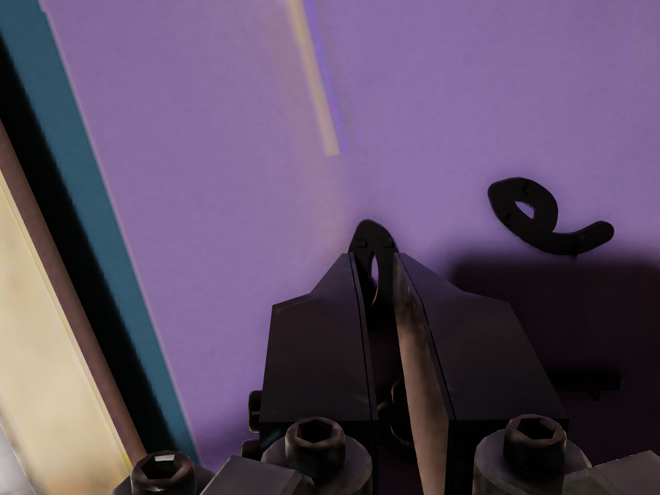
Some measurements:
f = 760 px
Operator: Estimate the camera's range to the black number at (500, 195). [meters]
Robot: 0.132 m
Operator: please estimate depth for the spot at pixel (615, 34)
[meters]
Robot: 0.130 m
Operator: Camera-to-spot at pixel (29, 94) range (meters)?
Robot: 0.122 m
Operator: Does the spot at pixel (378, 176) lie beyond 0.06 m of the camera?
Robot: yes
